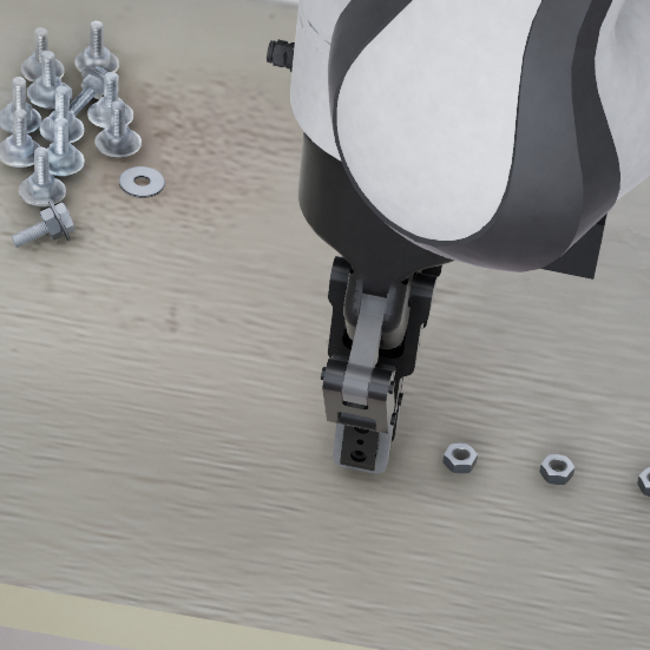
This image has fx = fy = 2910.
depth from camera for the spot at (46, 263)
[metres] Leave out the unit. 1.25
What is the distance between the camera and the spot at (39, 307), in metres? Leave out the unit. 1.22
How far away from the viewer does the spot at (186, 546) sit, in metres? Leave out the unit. 1.13
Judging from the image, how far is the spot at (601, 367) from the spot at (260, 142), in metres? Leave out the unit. 0.20
